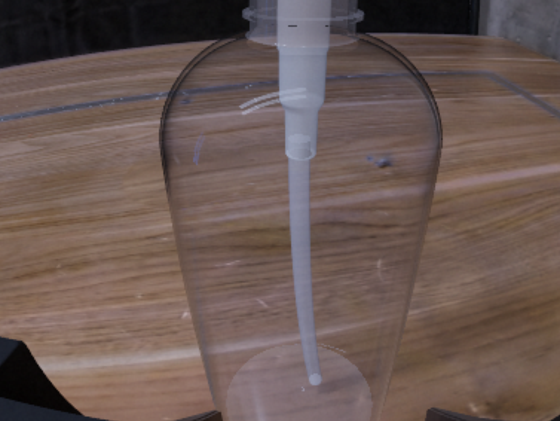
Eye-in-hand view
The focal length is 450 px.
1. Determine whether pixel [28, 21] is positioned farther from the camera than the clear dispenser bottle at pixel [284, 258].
Yes.
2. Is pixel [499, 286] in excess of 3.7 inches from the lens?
Yes.
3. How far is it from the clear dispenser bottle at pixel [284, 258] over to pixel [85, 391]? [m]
Estimated: 0.149 meters.
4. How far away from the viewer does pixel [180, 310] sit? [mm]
I'd say 226 millimeters.
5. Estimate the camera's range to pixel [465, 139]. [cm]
The depth is 39.0 centimeters.
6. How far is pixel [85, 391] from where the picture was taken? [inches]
It's about 7.2 inches away.
